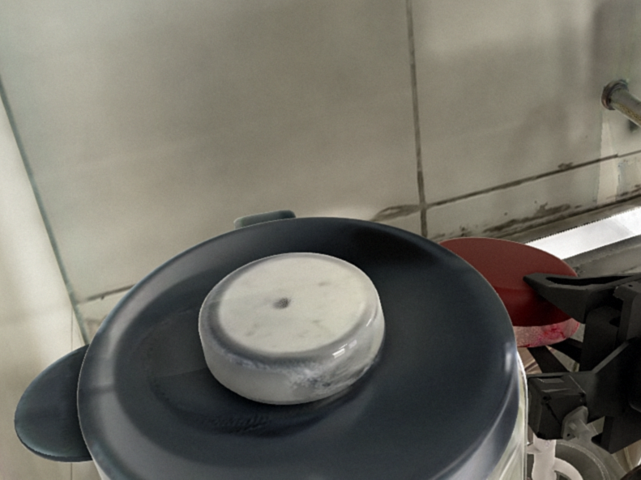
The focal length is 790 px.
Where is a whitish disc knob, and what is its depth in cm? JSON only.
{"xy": [311, 350], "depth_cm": 21.8}
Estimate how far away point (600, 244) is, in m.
0.899
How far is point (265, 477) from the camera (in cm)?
19.9
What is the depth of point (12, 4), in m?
0.603
